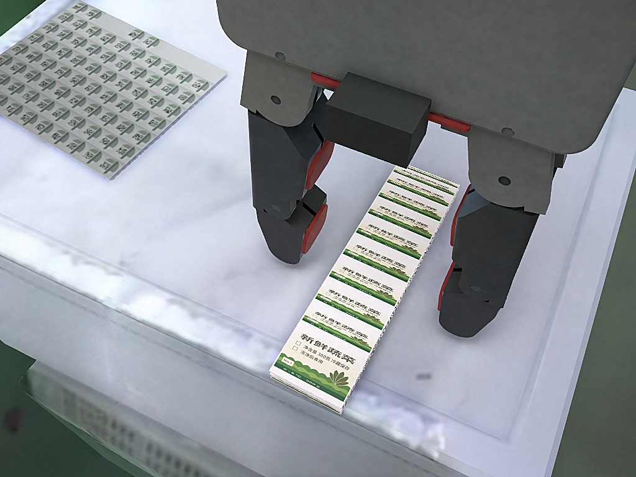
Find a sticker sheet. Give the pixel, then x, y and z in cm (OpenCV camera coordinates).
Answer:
[66, 85], at (-22.7, -13.8, 57.1)

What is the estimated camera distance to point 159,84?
0.572m

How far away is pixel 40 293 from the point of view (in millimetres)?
507

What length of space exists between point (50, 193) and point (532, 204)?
37.8 cm

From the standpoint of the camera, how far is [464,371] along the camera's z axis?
42.2 cm

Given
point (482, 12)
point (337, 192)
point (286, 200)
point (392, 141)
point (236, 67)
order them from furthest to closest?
1. point (236, 67)
2. point (337, 192)
3. point (286, 200)
4. point (392, 141)
5. point (482, 12)

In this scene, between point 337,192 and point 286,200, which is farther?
point 337,192

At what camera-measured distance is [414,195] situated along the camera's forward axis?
19.03 inches

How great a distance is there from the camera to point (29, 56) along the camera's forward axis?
1.943 ft

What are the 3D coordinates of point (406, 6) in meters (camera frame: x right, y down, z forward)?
(0.034, -0.090, 0.244)

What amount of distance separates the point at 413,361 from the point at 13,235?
0.311 m

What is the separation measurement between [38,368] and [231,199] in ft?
1.341

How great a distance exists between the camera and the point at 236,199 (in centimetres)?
50.3

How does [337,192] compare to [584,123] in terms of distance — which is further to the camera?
[337,192]

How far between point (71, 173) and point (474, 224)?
34.4cm

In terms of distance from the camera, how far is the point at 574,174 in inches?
20.43

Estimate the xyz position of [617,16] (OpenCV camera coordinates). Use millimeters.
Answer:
(99, -74, 210)

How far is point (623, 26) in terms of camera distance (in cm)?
21.2
